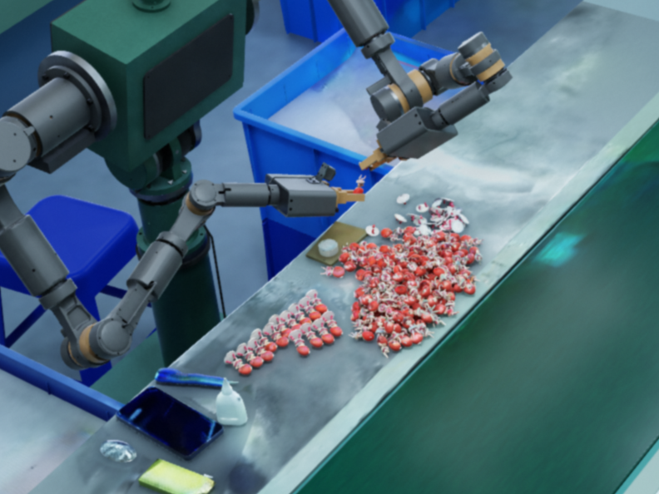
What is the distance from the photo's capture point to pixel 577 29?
3613 millimetres

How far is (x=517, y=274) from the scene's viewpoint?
2.98m

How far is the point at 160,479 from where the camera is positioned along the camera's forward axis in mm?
2650

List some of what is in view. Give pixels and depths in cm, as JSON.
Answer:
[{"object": "dark rectangular slab", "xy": [190, 426], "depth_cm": 274.0}]

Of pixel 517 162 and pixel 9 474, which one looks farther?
pixel 517 162

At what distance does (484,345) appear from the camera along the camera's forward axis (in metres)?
2.84

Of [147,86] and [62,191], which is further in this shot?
[62,191]

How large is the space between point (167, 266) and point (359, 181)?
1.273 ft

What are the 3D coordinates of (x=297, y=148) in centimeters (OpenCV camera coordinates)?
(-7.1, -21.8, 373.0)

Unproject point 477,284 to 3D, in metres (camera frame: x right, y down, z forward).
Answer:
(0.260, 0.067, 2.967)

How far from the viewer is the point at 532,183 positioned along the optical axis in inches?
125.62

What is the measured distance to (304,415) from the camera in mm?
2751

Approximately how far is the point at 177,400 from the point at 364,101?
50.97 inches

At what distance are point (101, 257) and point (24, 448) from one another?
66.8cm

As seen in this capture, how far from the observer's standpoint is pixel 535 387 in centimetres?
275.1

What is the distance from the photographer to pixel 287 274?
304.6 centimetres

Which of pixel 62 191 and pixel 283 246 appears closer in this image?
pixel 283 246

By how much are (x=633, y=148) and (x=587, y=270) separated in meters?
0.39
